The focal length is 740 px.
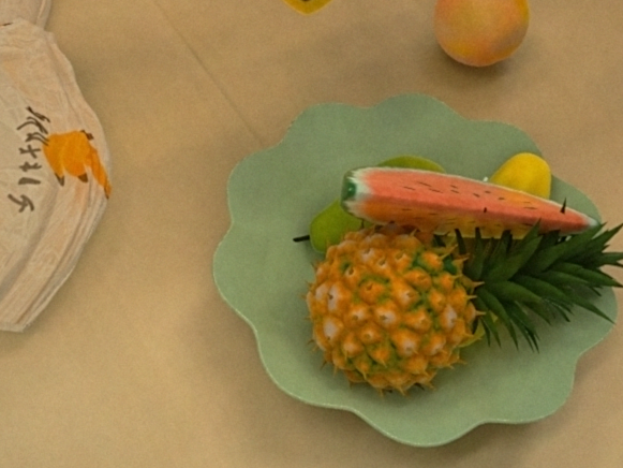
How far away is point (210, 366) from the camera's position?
1.472 feet

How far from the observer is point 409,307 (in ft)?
1.221

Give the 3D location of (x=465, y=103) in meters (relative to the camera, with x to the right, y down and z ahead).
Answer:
(0.124, -0.105, 0.584)

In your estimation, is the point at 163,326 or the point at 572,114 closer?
the point at 163,326

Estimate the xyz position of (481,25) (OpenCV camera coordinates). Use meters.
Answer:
(0.131, -0.160, 0.552)

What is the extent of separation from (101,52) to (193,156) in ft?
0.425

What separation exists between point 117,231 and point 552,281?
0.278m

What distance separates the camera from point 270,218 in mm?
467

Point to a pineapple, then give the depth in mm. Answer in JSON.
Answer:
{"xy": [357, 305], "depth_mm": 377}

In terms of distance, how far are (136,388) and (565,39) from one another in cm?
46.2

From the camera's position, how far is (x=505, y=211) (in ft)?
1.258

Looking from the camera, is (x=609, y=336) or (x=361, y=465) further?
(x=609, y=336)

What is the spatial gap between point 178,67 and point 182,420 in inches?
11.16

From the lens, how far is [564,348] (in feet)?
1.366

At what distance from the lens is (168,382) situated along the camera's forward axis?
442 mm

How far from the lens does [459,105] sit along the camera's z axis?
582 mm

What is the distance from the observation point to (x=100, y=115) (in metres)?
0.550

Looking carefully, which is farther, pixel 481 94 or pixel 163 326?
pixel 481 94

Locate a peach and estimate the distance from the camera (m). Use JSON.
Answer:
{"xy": [485, 6], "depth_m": 0.549}
